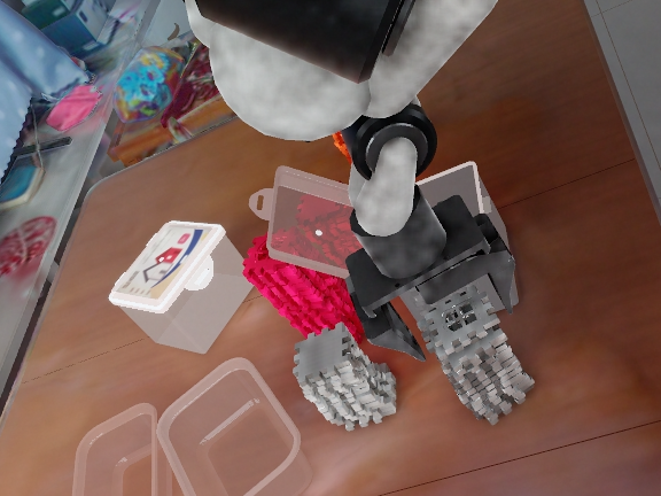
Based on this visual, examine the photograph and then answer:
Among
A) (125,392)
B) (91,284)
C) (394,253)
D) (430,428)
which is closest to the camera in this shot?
(394,253)

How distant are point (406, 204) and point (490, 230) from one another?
98 millimetres

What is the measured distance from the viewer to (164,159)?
4.593 feet

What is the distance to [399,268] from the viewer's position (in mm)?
644

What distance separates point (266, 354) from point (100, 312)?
0.324 metres

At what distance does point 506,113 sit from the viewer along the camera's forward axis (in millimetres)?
1038

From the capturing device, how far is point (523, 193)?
3.034 feet

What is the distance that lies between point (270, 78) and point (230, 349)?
26.83 inches

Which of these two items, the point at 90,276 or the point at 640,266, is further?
the point at 90,276

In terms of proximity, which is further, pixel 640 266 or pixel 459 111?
pixel 459 111

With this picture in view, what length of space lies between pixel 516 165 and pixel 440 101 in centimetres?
20.0

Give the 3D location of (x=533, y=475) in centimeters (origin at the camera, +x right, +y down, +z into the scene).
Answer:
(15.5, 17.5, 68.9)

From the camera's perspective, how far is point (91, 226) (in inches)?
53.59

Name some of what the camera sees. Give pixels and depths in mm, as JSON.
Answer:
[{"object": "red tile", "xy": [272, 265], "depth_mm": 824}, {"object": "clear plastic bowl", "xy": [239, 419], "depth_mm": 898}, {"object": "white plastic box", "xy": [197, 286], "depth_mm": 975}, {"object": "plain grey tile", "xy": [319, 354], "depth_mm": 772}, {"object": "grey grid block", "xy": [438, 326], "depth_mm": 724}]

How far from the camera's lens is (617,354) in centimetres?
72.9

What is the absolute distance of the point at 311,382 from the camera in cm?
76.8

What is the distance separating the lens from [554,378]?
0.743 meters

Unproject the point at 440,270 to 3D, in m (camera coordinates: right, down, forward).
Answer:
(0.078, 0.016, 0.643)
